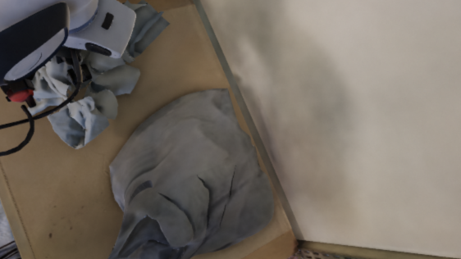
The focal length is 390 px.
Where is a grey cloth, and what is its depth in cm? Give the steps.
Location: (181, 156)
Edges: (149, 118), (195, 255)
Size in the image = √((195 - 149)² + (255 - 118)²) = 145 px
Actual size ≈ 25.1 cm
Depth = focal length × actual size / size in the image = 390 × 25.1 / 145 = 67.5 cm
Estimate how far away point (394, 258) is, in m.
0.559
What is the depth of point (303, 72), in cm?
63.0
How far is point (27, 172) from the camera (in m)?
0.622
